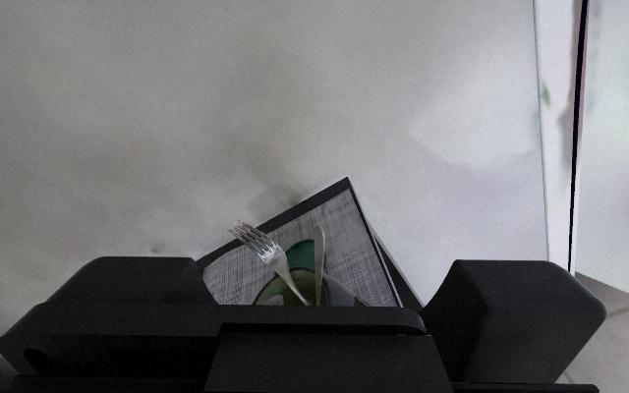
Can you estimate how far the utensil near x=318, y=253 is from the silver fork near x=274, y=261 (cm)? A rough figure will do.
6 cm
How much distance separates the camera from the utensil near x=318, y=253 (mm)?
218 mm
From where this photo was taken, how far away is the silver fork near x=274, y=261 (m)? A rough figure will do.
0.26 m
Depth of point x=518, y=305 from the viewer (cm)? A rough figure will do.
4 cm
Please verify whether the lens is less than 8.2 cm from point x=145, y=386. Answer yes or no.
yes
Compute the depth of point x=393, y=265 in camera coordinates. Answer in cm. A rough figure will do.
58 cm
